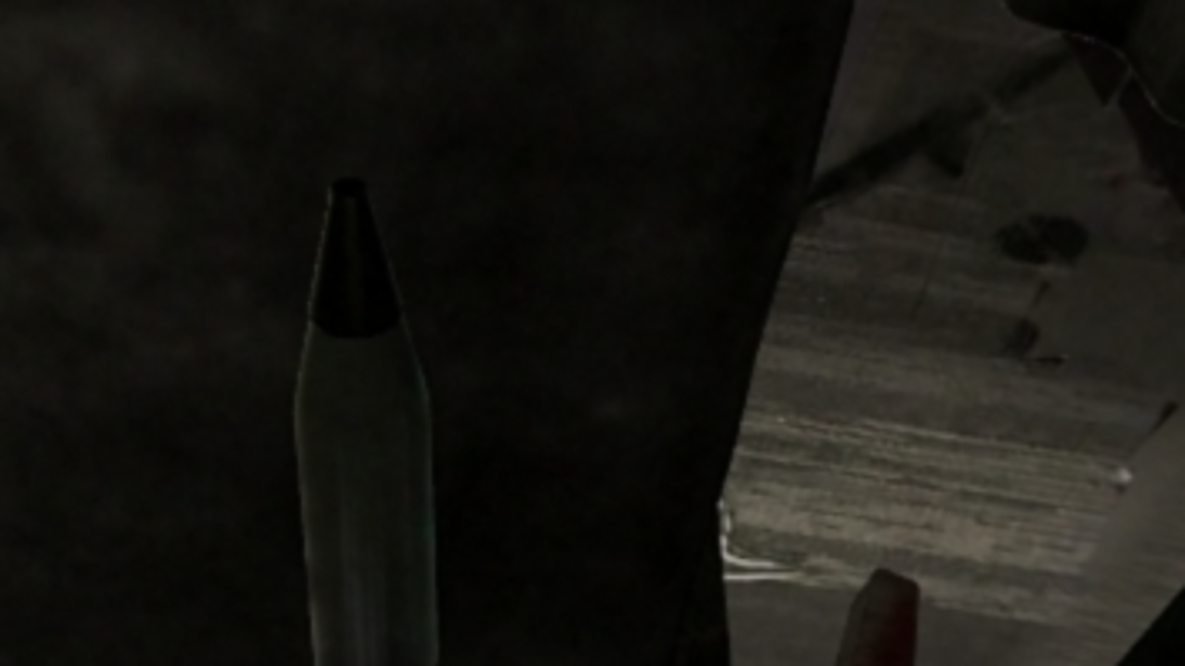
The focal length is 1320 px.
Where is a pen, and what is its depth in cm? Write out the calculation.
Location: (393, 654)
Edge pixels: (311, 636), (438, 632)
Size in the image = √((438 − 311)² + (636 − 632)²) = 127 px
Actual size ≈ 1.1 cm
Distance = focal length × actual size ÷ size in the image = 1320 × 1.1 ÷ 127 = 11.4 cm
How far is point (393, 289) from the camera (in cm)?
8.9
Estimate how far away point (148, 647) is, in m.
0.16
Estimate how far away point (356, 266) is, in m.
0.09
